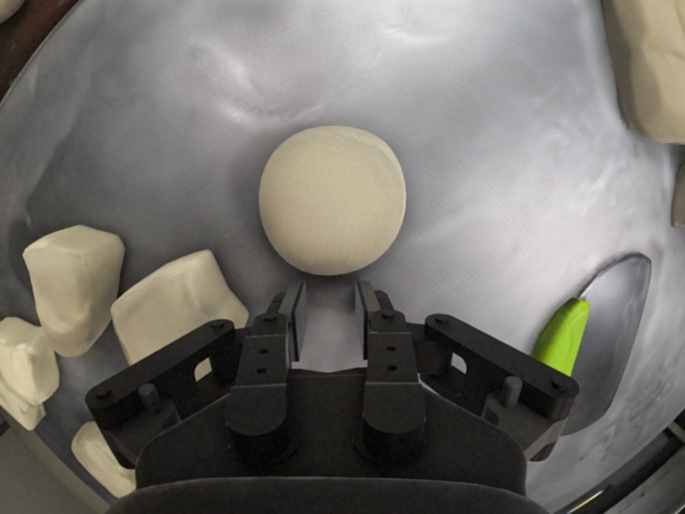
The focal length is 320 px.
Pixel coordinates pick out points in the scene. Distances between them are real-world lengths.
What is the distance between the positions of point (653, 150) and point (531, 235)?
13.0 cm

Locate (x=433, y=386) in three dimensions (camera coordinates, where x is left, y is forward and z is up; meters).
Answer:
(-0.032, 0.105, -0.046)

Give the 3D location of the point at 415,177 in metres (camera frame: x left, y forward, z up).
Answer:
(-0.035, 0.148, 0.038)

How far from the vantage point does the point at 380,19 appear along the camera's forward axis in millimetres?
126

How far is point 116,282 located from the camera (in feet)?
0.501

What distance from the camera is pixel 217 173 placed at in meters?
0.145

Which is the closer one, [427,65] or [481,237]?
[427,65]

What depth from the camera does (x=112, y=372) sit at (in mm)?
177

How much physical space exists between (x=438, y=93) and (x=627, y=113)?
0.130 metres

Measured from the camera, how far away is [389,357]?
7.8 cm

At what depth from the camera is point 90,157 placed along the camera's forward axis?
138 millimetres

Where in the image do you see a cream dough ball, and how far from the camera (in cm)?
(308, 213), 11.2 cm

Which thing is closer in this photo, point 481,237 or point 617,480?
point 481,237

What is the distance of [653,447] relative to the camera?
0.720 metres

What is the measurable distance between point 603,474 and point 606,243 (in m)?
0.324

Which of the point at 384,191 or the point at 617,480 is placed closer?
the point at 384,191

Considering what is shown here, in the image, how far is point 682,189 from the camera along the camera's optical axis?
0.141 meters

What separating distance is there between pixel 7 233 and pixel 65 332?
11.5 cm
